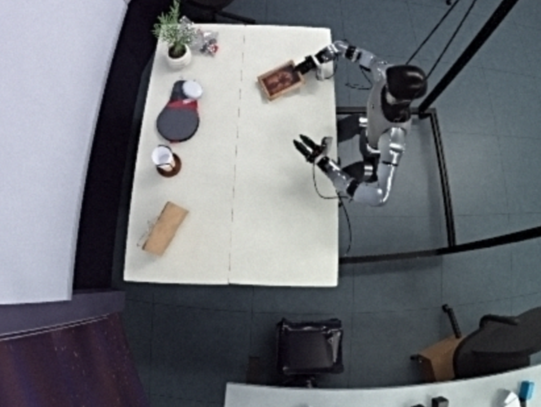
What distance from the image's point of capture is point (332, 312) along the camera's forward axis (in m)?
2.073

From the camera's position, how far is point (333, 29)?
2447 mm

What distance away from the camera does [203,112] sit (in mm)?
1444

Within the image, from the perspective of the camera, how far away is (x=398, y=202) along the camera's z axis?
220.6 centimetres

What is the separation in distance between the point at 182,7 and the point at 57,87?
1.745 m

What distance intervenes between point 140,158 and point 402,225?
1.614m

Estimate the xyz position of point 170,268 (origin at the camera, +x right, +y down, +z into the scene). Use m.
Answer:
(-0.378, 0.253, 1.322)

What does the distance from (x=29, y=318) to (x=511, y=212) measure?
112.98 inches

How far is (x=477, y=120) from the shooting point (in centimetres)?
233.2

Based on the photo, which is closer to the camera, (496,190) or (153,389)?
(153,389)

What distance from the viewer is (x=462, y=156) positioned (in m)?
2.275

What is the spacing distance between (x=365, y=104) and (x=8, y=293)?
228.0 cm

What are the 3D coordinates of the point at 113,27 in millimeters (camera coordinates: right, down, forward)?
(-807, -884, 1544)

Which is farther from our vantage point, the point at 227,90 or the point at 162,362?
the point at 162,362

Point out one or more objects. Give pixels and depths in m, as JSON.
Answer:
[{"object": "brown paper bag", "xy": [167, 229], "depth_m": 1.288}, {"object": "green plant", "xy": [177, 55], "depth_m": 1.424}]

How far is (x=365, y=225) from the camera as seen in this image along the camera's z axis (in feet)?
7.135

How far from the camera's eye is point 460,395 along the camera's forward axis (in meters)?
1.297

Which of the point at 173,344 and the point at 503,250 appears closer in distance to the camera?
the point at 173,344
